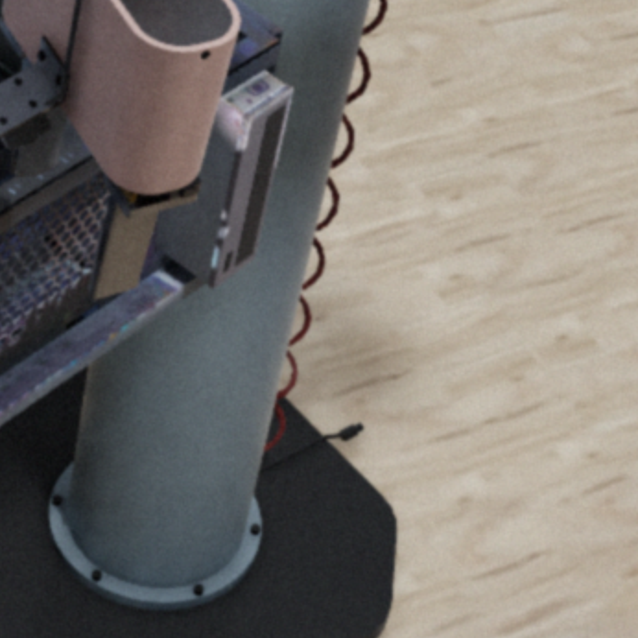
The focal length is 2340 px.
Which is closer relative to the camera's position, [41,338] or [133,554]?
[41,338]

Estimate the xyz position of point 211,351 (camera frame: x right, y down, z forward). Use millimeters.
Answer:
(-93, 28, 2033)

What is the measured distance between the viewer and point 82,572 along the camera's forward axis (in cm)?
226.2

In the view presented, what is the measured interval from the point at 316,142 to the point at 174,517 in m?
0.458

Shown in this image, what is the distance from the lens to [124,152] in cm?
107.8

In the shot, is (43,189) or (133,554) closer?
(43,189)

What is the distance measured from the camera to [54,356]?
4.750 ft

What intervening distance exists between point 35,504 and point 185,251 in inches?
34.95

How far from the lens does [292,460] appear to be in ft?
7.958

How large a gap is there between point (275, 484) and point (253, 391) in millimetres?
316

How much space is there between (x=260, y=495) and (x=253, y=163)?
995 millimetres

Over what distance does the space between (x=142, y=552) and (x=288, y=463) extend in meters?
0.247

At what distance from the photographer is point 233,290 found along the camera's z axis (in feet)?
6.505

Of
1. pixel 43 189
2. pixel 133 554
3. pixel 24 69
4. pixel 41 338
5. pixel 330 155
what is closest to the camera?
pixel 24 69

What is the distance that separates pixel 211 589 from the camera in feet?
7.462

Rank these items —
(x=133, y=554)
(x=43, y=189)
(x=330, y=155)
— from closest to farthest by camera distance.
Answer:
1. (x=43, y=189)
2. (x=330, y=155)
3. (x=133, y=554)

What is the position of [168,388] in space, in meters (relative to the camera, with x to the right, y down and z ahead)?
(-0.132, 0.061, 2.069)

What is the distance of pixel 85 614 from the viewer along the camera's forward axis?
2243 millimetres

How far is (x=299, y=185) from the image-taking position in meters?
1.923

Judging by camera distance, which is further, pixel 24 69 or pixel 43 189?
pixel 43 189

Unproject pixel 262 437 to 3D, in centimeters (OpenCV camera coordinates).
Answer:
(-5.2, 11.1, 218.8)

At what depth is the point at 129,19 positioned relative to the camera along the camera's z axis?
1.032 meters

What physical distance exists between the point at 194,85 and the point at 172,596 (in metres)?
1.272
